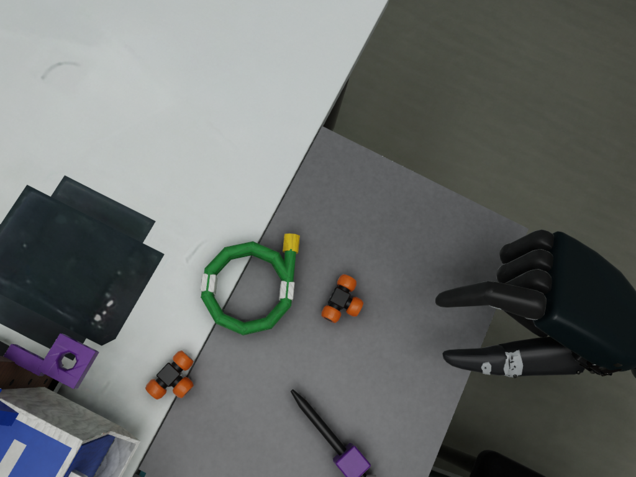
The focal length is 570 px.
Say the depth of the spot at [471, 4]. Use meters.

about 1.523 m

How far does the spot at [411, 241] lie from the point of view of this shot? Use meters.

about 0.580 m

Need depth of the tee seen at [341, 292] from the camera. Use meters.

about 0.544 m

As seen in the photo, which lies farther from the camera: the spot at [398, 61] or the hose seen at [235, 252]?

the spot at [398, 61]

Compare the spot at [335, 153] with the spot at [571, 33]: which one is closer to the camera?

the spot at [335, 153]

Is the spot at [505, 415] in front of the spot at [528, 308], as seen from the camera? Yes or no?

no

